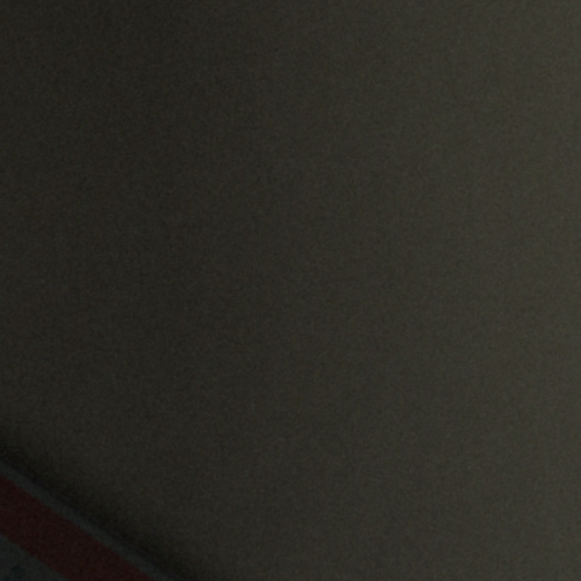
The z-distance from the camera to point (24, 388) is 0.323 m.
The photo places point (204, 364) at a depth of 0.332 m.
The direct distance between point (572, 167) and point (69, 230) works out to 0.064 m.
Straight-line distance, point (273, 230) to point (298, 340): 0.014 m.
